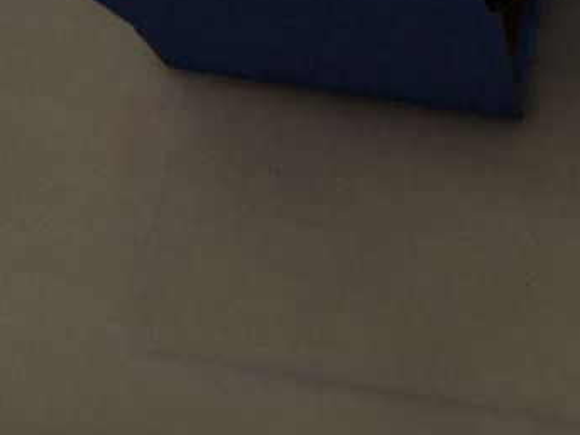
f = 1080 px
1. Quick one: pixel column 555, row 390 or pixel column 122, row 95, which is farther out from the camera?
pixel column 122, row 95
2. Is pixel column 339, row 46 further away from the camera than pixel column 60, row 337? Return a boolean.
false
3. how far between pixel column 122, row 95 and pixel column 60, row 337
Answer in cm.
~20.9 centimeters
